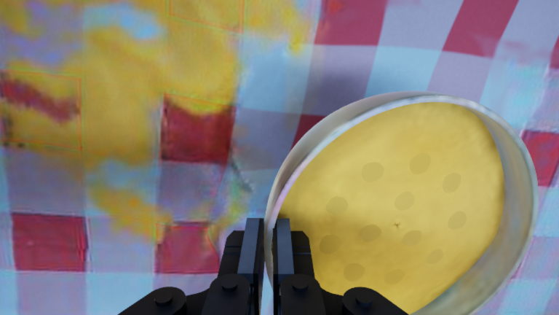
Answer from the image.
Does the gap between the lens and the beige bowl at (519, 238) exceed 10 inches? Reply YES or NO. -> NO.
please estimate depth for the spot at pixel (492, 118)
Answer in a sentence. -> From the lens, the spot at pixel (492, 118) is about 15.0 centimeters away.
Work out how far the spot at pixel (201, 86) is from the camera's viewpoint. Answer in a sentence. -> The spot at pixel (201, 86) sits 22.5 centimeters from the camera.
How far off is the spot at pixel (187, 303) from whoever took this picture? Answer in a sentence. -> Measured from the camera, the spot at pixel (187, 303) is 12.1 centimeters away.
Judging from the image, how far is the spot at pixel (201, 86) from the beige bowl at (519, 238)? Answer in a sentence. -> The distance separating the spot at pixel (201, 86) and the beige bowl at (519, 238) is roughly 17.2 centimeters.
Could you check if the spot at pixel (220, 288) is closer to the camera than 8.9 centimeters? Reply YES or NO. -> NO.
